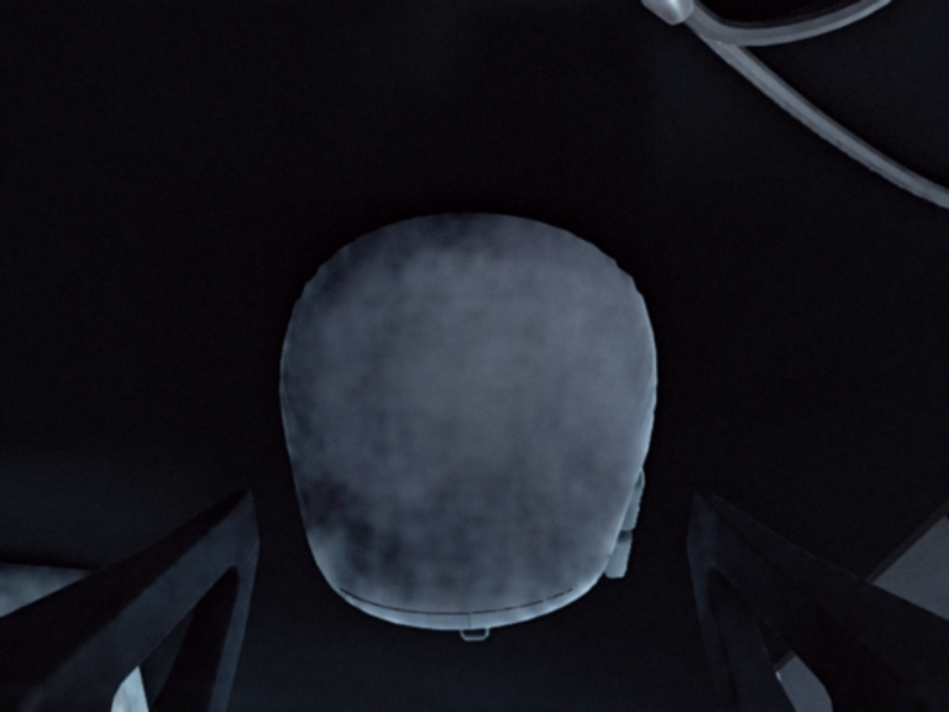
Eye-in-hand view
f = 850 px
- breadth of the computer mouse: 0.06 m
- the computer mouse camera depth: 0.12 m
